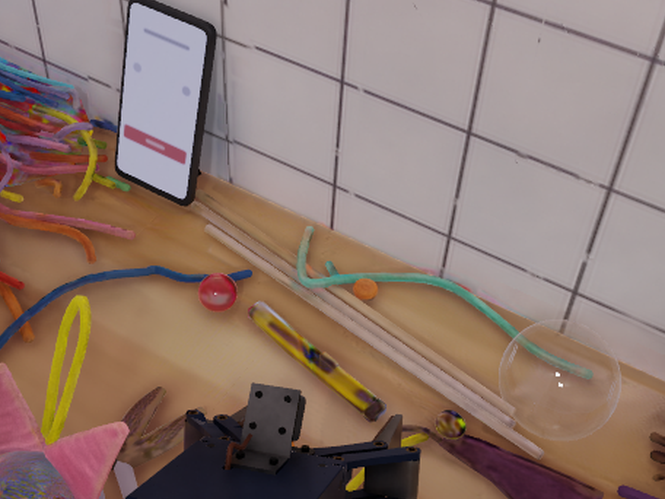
From this vantage point, how far off is the phone at (184, 53)?
A) 123.1 cm
B) 72.7 cm
B

How far apart are the surface at (314, 450) and the surface at (196, 139) in real space, point to point?
A) 6.9 cm
B) 15.0 cm
C) 32.7 cm
D) 71.4 cm
C

dist the phone at (184, 53) to the long pale rod at (425, 364)?
A) 29.5 cm
B) 59.5 cm
A

What depth would a depth sensor at the camera report for the long pale rod at (425, 364)?
A) 295.6 cm
B) 68.8 cm
C) 142.6 cm
D) 612.6 cm
B

